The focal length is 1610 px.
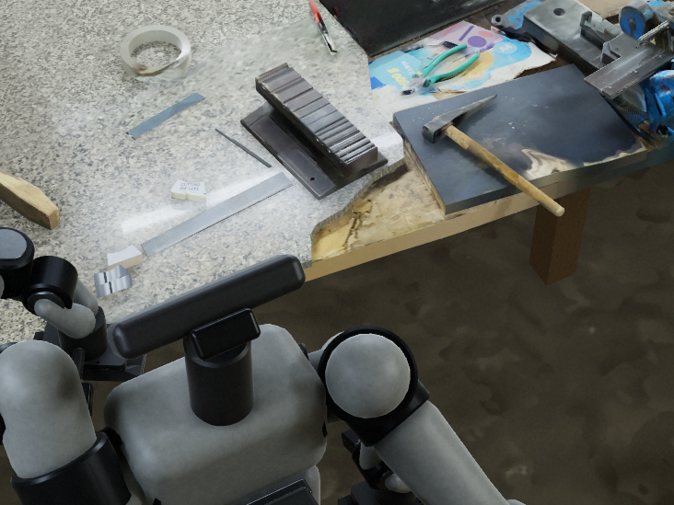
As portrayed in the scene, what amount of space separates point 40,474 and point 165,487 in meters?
0.115

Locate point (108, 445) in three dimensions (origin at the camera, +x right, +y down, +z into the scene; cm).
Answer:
(-20.7, 17.5, 145.8)

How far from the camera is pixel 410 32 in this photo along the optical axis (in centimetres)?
249.4

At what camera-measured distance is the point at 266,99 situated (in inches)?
91.91

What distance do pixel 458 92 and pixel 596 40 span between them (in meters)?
0.222

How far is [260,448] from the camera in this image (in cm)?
149.8

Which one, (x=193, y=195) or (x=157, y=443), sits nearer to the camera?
(x=157, y=443)

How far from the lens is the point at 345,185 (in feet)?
7.484

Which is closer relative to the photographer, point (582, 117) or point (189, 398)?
point (189, 398)

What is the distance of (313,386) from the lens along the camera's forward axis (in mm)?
1504

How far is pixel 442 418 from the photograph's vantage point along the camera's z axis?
1.678 m

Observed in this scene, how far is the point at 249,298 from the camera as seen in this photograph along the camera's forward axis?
1.395 meters

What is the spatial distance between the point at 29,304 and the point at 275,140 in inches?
23.91

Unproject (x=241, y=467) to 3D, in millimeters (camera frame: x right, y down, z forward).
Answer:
(-89, 202, 1505)

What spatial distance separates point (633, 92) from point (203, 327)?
1171mm

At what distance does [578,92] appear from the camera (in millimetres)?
2401

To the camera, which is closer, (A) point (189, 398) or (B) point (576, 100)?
(A) point (189, 398)

